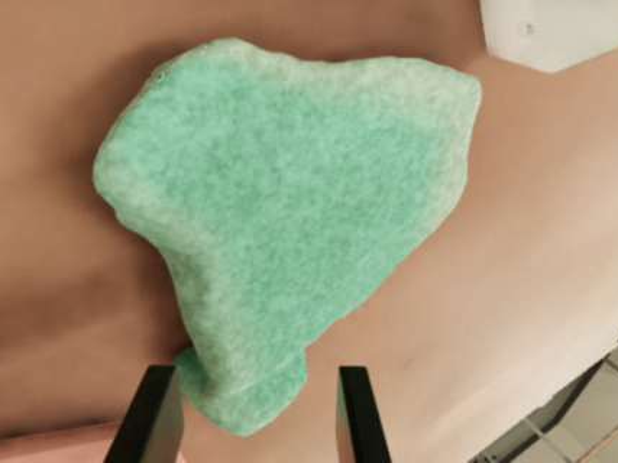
less depth (the point at (458, 329) vs the green cloth at (330, 191)) = The green cloth at (330, 191).
the point at (154, 256) depth (from camera) = 6.1 inches.
the point at (547, 29) distance from lens = 6.0 inches.
distance from camera to the point at (233, 154) = 4.7 inches.
the green cloth at (330, 191) ↔ the point at (233, 154) distance = 1.8 inches.
